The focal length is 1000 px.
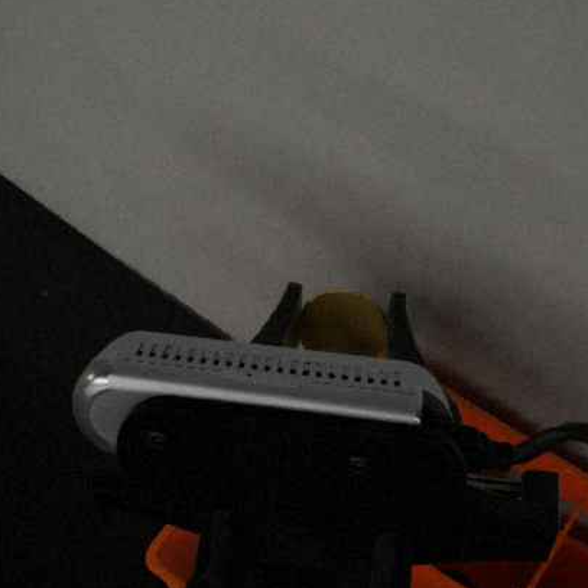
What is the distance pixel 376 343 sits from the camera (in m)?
0.38

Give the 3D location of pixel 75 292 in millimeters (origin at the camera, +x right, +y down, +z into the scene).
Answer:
(-134, -1, 608)

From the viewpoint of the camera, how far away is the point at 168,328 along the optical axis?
0.59 m

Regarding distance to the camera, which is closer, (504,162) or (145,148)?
(504,162)

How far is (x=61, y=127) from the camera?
0.53 m

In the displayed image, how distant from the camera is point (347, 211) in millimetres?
398

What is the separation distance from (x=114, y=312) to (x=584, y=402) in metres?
0.31

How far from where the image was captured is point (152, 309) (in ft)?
1.97

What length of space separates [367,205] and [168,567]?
6.72 inches

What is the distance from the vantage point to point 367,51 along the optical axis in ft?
1.04

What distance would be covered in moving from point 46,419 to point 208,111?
0.777 feet

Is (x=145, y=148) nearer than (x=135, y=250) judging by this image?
Yes

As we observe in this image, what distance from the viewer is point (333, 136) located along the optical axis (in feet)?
1.20

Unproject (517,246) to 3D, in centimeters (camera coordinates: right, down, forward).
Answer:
(7.6, -1.6, 33.9)

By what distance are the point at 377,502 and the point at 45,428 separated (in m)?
0.37

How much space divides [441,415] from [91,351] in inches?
15.16

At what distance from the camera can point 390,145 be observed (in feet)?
1.13

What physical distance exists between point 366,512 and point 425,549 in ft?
0.31

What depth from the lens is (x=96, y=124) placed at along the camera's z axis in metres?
0.50

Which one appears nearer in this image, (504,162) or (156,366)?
(156,366)

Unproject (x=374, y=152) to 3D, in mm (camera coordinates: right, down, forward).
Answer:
(29, -51, 355)

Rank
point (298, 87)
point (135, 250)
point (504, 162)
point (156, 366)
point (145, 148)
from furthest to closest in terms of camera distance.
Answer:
point (135, 250)
point (145, 148)
point (298, 87)
point (504, 162)
point (156, 366)

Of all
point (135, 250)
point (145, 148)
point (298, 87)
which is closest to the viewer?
point (298, 87)
